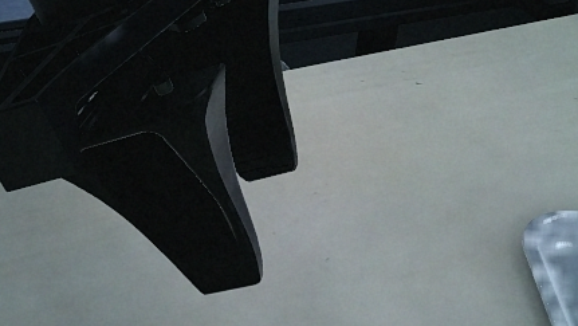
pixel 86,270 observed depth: 40 centimeters
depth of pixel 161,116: 21 centimeters
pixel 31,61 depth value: 22 centimeters
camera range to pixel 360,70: 57 centimeters
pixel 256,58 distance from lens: 29 centimeters
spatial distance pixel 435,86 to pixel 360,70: 5 centimeters
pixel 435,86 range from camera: 56 centimeters
